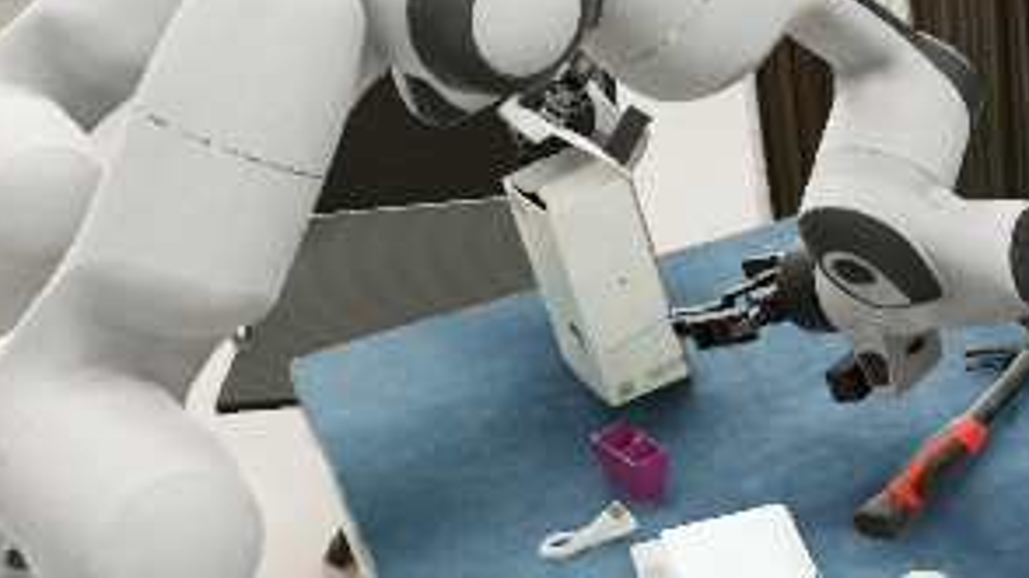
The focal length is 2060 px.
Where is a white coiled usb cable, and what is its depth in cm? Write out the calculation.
Pixel: (607, 530)
Edges: (550, 556), (629, 513)
Size in pixels = √((629 − 550)² + (556 − 513)²) = 90 px
Real size ≈ 7.3 cm
Distance from the camera = focal length × real size / size in pixels = 2060 × 7.3 / 90 = 167.1 cm
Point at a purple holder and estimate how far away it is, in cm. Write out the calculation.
Pixel: (624, 446)
Edges: (591, 435), (664, 483)
Size in pixels = √((664 − 591)² + (483 − 435)²) = 87 px
Real size ≈ 7.2 cm
Distance from the camera = focal length × real size / size in pixels = 2060 × 7.2 / 87 = 170.5 cm
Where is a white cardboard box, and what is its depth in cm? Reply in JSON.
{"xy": [568, 197], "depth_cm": 169.1}
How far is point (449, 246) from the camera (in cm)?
271.5
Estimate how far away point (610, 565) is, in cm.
155.0
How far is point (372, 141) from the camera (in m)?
2.836
